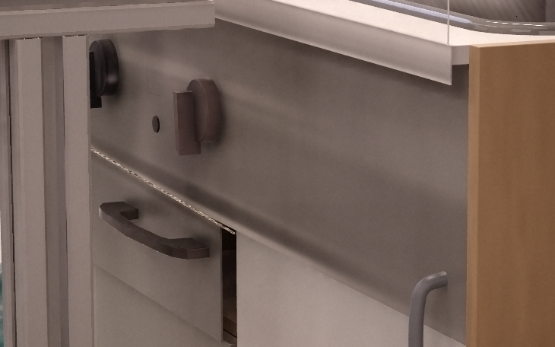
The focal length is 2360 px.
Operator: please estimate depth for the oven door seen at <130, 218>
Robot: 1.65 metres
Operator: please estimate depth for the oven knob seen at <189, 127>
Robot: 1.52 metres
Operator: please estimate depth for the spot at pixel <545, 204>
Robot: 1.20 metres
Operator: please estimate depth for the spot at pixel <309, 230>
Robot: 1.39 metres
